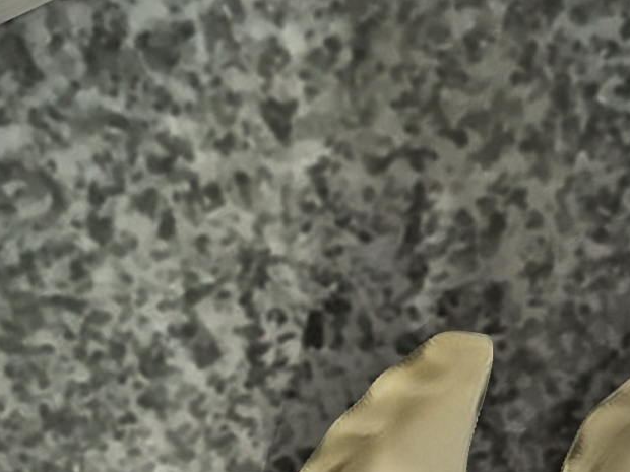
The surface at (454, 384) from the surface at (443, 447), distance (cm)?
1.4 cm.
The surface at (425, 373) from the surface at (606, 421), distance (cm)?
4.5 cm.
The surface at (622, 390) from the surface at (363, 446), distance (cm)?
6.4 cm.
